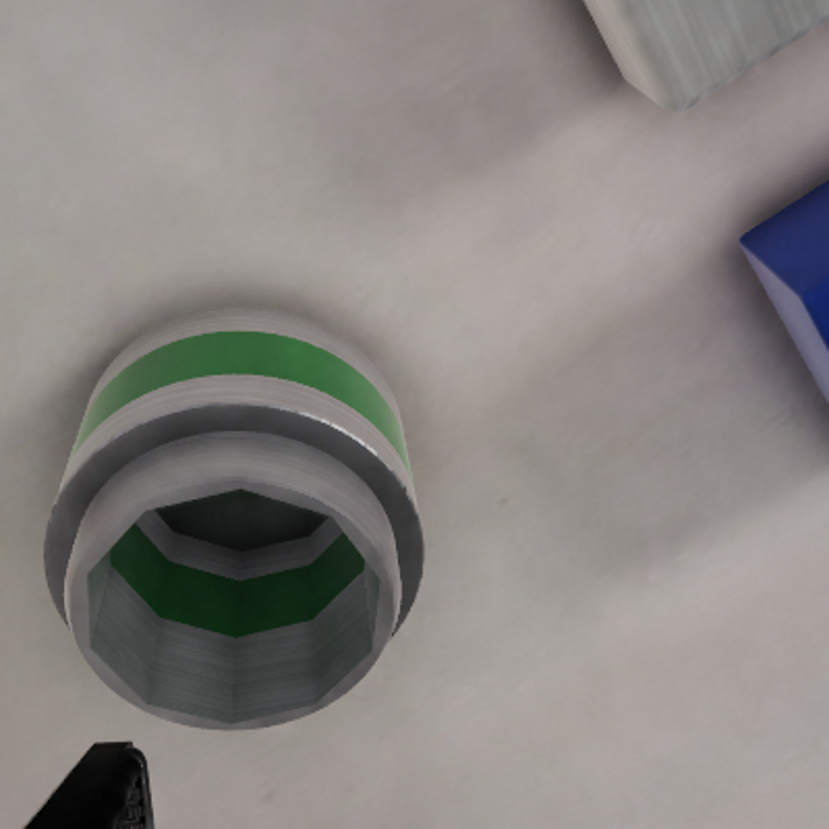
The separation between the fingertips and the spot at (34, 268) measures 10.4 cm.
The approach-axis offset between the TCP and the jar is 5.6 cm.
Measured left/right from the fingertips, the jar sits 4.1 cm left.
